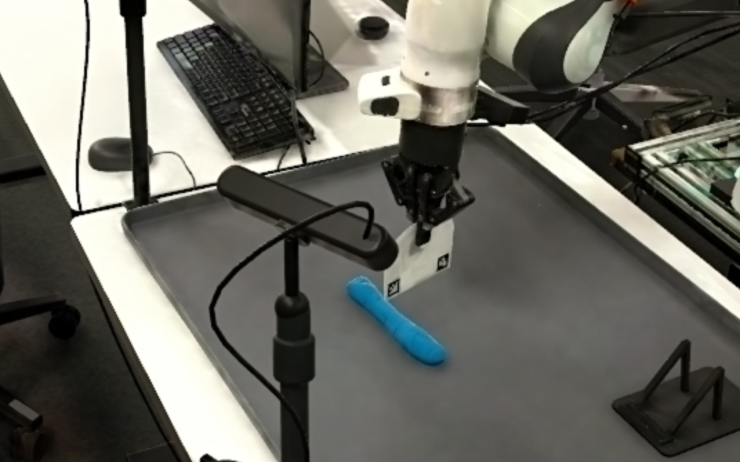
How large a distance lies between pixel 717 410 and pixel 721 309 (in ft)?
0.666

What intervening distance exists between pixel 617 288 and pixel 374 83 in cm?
47.4

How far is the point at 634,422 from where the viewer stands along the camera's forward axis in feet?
4.791

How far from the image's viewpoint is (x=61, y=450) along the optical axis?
2.415 m

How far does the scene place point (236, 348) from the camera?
61.62 inches

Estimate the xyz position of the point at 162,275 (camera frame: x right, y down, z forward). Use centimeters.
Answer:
(-27.6, 5.9, 169.2)

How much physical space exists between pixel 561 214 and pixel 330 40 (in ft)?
2.306

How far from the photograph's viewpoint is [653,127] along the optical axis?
2106 millimetres

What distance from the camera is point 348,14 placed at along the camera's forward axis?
2.463m

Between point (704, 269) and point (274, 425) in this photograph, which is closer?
point (274, 425)

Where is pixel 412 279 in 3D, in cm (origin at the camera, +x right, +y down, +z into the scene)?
(5.1, 5.9, 156.9)

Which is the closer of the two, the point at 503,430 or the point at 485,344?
the point at 503,430

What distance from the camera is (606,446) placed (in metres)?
1.436

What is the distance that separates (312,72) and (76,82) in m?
0.410

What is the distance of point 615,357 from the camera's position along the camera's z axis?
1.569 m

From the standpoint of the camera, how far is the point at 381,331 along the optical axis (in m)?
1.601

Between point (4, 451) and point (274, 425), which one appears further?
point (4, 451)

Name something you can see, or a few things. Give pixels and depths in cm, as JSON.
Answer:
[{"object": "white semi-oval board", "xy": [439, 247], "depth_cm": 158.4}]
